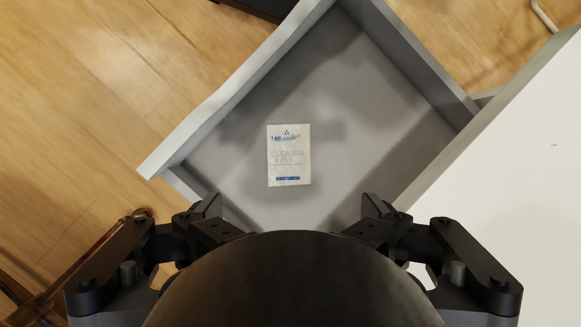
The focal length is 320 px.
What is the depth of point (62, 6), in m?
0.920
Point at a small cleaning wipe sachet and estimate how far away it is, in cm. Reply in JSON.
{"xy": [285, 159], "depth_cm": 41.6}
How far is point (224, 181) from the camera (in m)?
0.411
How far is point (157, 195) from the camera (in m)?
0.989
